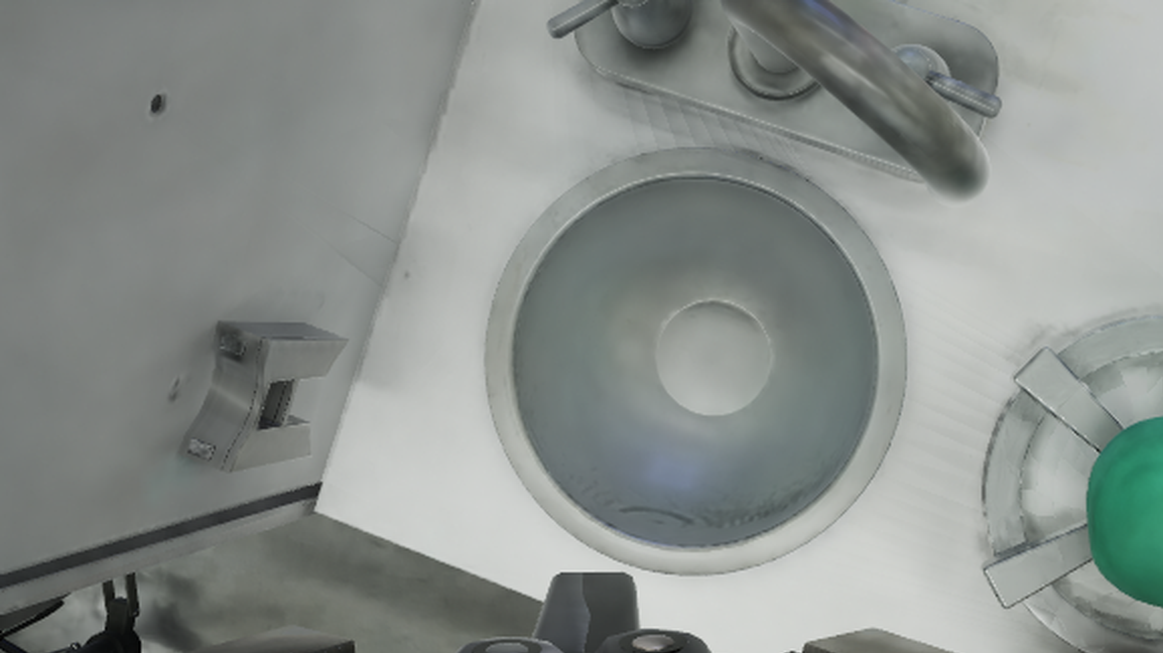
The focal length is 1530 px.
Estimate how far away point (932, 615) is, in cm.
58.3
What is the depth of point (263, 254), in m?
0.497
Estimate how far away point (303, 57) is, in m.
0.475
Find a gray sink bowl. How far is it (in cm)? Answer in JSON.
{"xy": [694, 414], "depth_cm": 65.7}
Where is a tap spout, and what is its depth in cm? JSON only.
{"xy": [944, 144], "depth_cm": 42.5}
